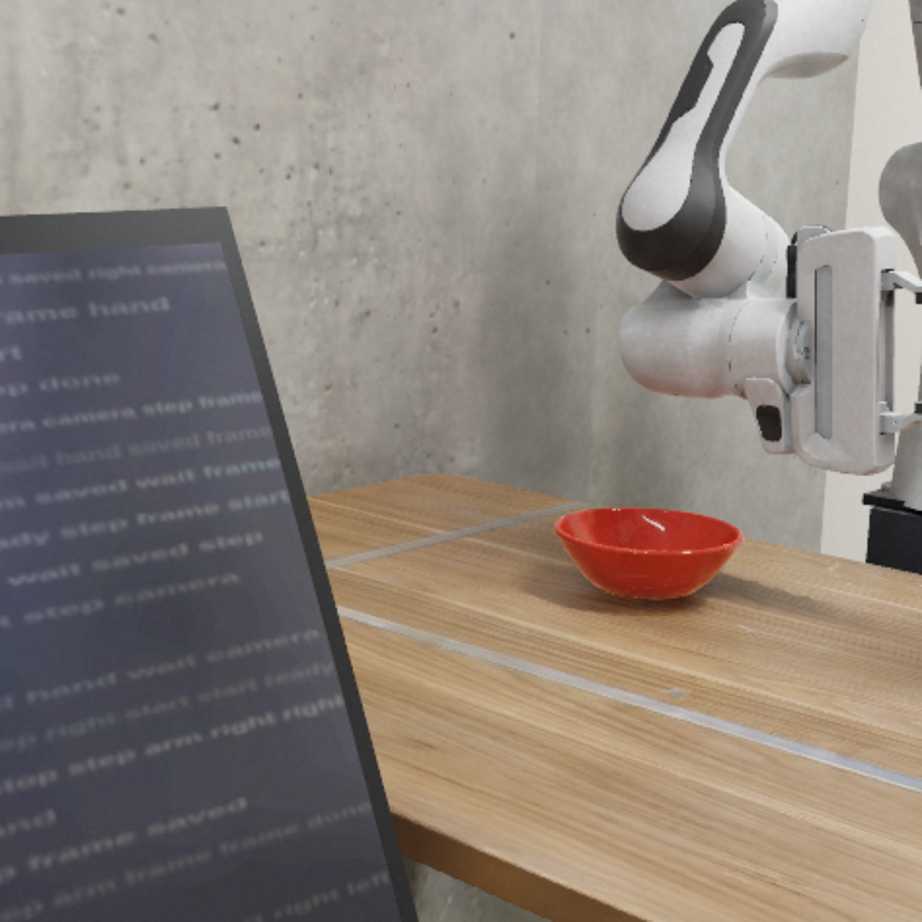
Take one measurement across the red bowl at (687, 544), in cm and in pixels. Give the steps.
Real size ~ 13.7 cm
Edge pixels: (565, 547), (728, 559)
Size in pixels = sqrt((728 - 565)**2 + (559 - 547)**2) = 163 px
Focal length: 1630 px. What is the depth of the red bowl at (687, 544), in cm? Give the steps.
Depth = focal length * real size / size in pixels = 1630 * 13.7 / 163 = 137.0 cm
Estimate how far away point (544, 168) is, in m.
1.964
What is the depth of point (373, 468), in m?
1.844
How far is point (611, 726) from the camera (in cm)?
109.9
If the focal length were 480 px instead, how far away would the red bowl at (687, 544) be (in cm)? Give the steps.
Depth = focal length * real size / size in pixels = 480 * 13.7 / 163 = 40.3 cm
